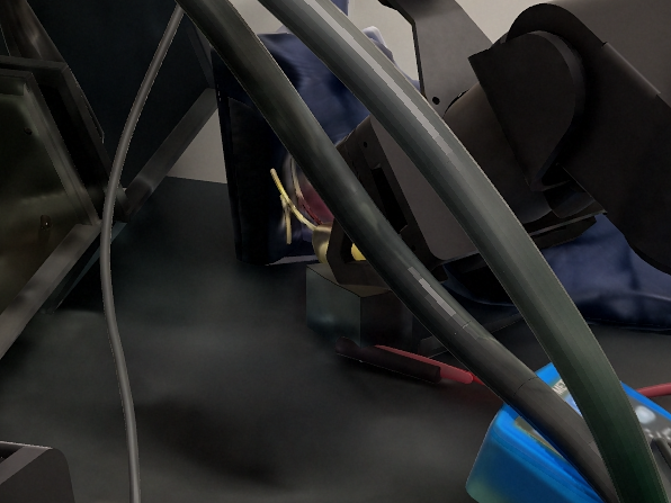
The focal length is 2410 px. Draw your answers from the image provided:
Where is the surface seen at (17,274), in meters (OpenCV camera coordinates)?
(-0.137, 0.010, 1.038)

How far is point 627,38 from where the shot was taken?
846mm

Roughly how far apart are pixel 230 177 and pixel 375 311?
0.360 feet

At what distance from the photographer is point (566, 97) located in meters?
0.851

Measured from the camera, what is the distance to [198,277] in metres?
1.110

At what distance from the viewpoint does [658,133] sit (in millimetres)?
830

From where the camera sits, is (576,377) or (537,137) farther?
(537,137)

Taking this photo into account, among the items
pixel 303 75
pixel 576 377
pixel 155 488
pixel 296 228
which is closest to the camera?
pixel 576 377

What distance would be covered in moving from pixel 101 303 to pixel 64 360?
0.185ft

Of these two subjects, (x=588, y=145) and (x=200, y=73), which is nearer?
(x=588, y=145)

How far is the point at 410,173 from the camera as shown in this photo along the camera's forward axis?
36.37 inches

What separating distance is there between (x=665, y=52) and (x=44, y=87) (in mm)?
297

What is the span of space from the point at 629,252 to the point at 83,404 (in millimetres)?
256

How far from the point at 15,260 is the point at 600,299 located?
259mm

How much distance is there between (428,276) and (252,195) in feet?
0.729

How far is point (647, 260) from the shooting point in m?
0.862

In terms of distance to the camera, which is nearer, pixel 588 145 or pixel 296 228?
pixel 588 145

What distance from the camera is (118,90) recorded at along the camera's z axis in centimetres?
117.2

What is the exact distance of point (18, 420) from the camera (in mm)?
986

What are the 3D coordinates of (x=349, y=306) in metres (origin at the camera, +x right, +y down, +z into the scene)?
(0.006, 0.024, 1.035)

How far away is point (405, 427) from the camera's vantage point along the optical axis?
99.0 centimetres

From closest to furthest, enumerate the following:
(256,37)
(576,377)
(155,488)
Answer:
1. (576,377)
2. (256,37)
3. (155,488)

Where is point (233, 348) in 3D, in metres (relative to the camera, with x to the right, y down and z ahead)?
(-0.044, 0.042, 1.048)
